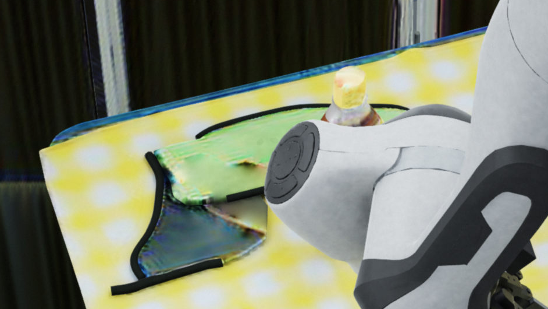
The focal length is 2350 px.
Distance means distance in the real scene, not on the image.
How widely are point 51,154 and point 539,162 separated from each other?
84.7 cm

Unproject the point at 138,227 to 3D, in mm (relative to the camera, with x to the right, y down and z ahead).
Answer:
(-129, 69, 2244)

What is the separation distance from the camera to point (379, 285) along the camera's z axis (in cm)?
170.5

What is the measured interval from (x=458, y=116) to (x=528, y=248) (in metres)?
0.152

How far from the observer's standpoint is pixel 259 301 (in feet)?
7.128

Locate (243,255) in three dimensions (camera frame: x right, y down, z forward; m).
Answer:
(-0.029, 0.095, 2.213)

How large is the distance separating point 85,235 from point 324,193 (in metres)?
0.516

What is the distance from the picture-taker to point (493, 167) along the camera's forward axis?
1.577 meters

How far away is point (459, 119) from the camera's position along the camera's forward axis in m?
1.758

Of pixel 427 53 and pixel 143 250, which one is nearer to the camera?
pixel 143 250

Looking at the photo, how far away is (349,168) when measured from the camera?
1.764 m

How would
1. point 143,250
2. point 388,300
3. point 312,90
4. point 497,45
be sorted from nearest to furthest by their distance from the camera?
1. point 497,45
2. point 388,300
3. point 143,250
4. point 312,90

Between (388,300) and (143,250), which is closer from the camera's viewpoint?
(388,300)

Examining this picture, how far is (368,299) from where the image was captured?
171.9 centimetres

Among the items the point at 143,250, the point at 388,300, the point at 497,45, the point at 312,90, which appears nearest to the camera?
the point at 497,45

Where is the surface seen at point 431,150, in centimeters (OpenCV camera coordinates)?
(11.7, -0.3, 174.3)

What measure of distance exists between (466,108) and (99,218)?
385mm

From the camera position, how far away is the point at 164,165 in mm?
2286

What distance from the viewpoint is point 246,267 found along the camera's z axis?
220.2 centimetres

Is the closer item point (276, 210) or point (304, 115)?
point (276, 210)

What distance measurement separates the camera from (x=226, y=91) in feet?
7.793

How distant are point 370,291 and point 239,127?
0.622m

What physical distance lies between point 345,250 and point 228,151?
49.0 centimetres
